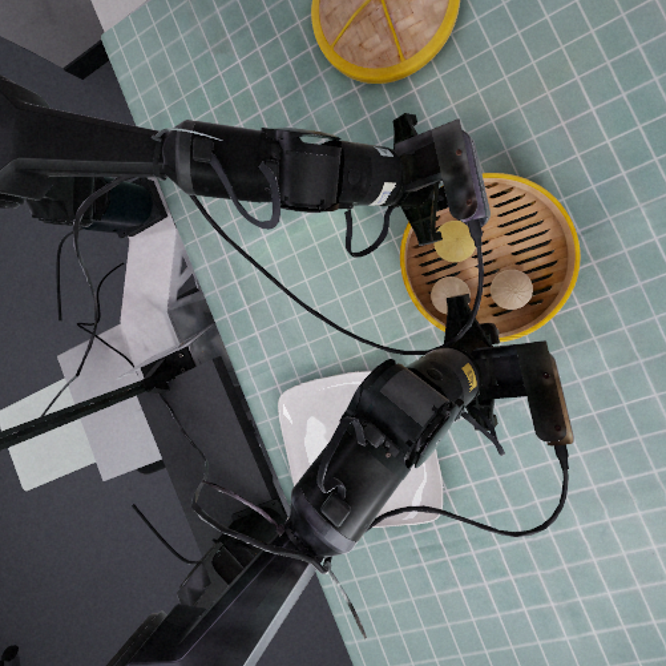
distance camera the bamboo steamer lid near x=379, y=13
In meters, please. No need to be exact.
Somewhere near 0.46m.
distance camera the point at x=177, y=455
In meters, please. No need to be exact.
Somewhere near 0.72m.
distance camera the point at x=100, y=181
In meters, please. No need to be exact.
Somewhere near 0.56m.
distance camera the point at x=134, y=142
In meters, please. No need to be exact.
Somewhere near 0.27m.
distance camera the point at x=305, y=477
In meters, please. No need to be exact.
Somewhere near 0.28m.
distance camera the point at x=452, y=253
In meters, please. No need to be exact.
Somewhere near 0.46m.
